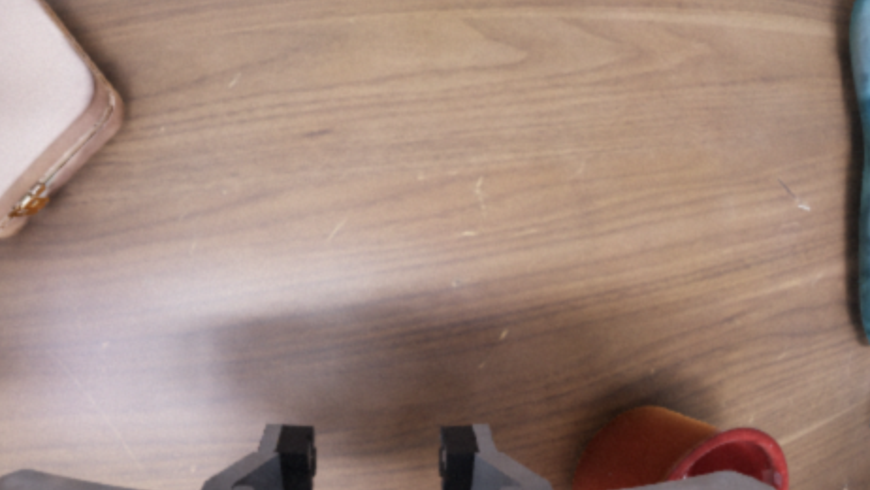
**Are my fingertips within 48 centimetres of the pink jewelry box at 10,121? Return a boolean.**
True

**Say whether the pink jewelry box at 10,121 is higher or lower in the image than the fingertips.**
Higher

